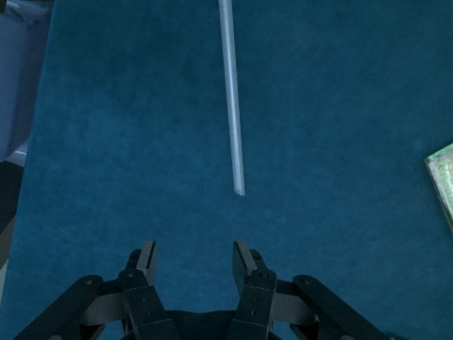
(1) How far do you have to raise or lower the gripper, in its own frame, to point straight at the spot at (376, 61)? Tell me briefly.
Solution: It's 13 cm up.
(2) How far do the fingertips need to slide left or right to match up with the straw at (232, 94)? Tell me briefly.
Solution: Around 4 cm right.
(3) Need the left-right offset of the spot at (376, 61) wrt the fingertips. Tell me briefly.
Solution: 17 cm right or so.
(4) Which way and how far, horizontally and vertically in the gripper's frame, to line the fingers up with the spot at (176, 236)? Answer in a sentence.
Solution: It's 2 cm left and 6 cm down in the gripper's frame.
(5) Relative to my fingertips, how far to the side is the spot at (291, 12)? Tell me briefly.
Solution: 8 cm right, roughly.
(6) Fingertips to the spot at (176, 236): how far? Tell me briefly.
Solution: 19 cm in a straight line.
